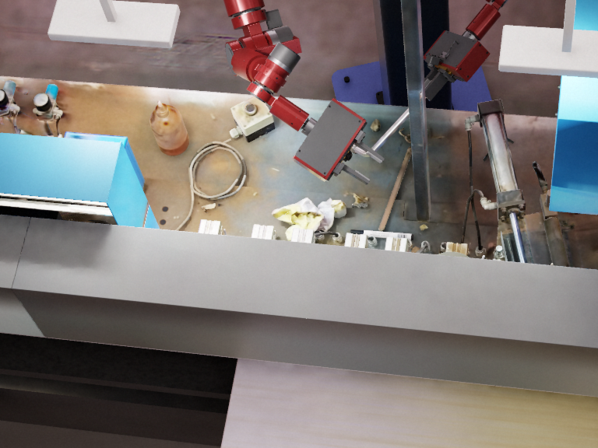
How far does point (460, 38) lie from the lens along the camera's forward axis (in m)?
3.182

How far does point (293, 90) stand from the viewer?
161.15 inches

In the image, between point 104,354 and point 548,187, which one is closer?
point 104,354

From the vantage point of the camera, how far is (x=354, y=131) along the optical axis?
2920mm

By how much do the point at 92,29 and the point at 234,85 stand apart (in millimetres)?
1571

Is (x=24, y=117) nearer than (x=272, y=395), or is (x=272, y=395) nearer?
(x=272, y=395)

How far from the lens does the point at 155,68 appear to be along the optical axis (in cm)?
418.4

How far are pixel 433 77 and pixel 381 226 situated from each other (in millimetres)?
355

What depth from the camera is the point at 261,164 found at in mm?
3341

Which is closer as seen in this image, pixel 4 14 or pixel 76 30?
pixel 76 30

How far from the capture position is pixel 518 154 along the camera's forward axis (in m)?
3.275

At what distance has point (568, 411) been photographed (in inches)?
106.57

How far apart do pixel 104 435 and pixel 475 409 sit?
88.9cm

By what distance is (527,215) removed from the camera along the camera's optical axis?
2.931 metres

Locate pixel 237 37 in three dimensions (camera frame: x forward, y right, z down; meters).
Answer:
(4.202, -0.183, -0.551)

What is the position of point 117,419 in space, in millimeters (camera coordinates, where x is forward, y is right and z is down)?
(3037, -388, 418)

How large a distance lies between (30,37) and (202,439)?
5.591ft
